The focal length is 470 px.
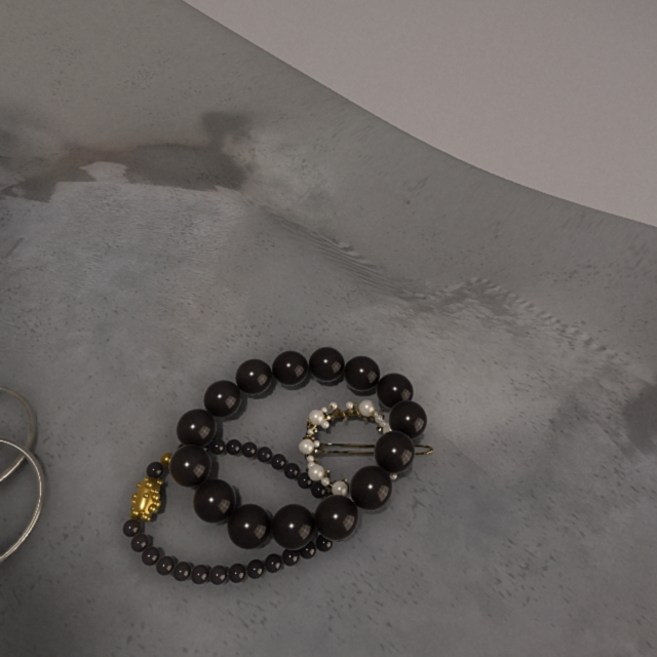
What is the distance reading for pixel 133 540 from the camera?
0.548 feet

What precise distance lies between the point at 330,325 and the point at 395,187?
0.529 ft

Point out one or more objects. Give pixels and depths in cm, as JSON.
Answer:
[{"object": "large black bead bracelet", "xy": [338, 510], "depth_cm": 16.1}, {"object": "small black bead bracelet", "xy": [219, 575], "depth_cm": 16.2}, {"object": "silver hoop", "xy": [34, 465], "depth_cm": 18.2}, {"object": "round white pearl hair clip", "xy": [320, 419], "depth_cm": 18.9}]

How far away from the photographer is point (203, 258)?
24.8cm

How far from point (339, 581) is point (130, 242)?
0.637 feet

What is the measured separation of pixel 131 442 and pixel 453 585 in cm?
13.5

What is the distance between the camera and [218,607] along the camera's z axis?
16.3 centimetres

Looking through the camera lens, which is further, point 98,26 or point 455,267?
point 98,26

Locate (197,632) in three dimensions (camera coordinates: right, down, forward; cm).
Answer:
(-4.4, 10.2, 15.8)

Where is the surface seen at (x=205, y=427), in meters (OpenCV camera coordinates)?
(-0.047, 0.038, 0.182)

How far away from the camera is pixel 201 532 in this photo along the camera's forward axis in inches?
6.90

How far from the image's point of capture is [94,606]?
162mm

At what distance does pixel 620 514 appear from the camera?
7.20 inches

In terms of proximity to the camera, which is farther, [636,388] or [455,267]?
[455,267]

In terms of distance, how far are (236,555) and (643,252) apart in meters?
0.268

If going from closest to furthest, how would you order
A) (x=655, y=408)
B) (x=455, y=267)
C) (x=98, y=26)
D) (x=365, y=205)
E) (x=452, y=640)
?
(x=452, y=640) → (x=655, y=408) → (x=455, y=267) → (x=365, y=205) → (x=98, y=26)

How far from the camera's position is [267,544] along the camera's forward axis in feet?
0.570

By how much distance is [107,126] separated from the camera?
33.3 centimetres
